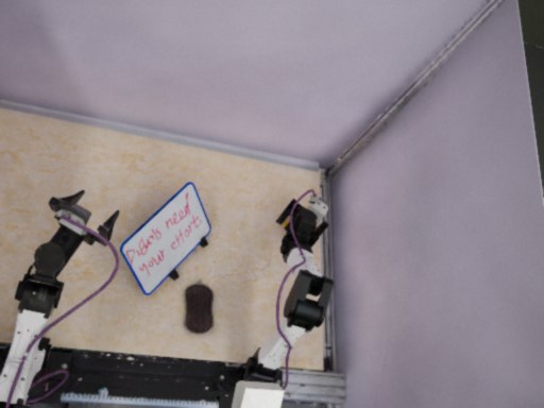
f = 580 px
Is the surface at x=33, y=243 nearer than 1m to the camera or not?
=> No
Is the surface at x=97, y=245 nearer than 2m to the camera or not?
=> Yes
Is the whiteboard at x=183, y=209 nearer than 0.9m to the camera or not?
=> No
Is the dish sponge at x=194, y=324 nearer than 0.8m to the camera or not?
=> No
